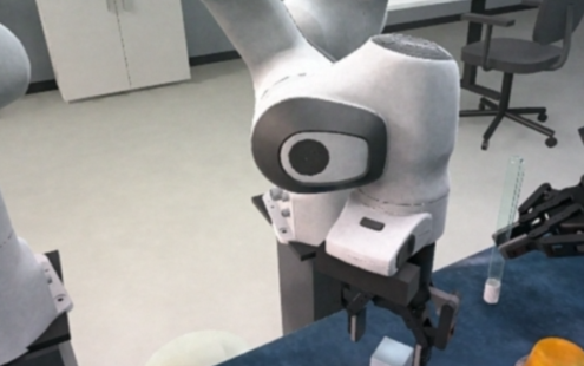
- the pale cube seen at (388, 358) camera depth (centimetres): 58.2
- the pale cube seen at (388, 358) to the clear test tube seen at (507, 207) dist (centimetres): 22.7
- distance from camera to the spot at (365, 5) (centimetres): 68.5
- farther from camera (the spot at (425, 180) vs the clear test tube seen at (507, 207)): clear test tube seen at (507, 207)
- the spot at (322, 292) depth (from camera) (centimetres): 83.6
